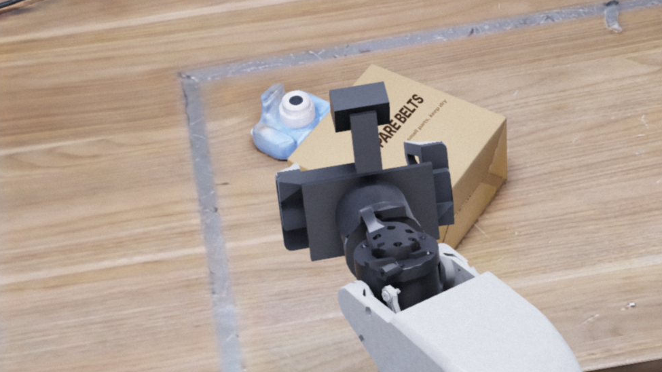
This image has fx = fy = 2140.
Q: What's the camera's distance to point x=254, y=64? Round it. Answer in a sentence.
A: Point x=254, y=64 is at a depth of 2.2 meters.
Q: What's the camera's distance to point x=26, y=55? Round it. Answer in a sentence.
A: Point x=26, y=55 is at a depth of 2.2 meters.
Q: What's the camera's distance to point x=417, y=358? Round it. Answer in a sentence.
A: Point x=417, y=358 is at a depth of 1.5 meters.
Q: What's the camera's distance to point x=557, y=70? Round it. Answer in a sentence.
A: Point x=557, y=70 is at a depth of 2.2 meters.
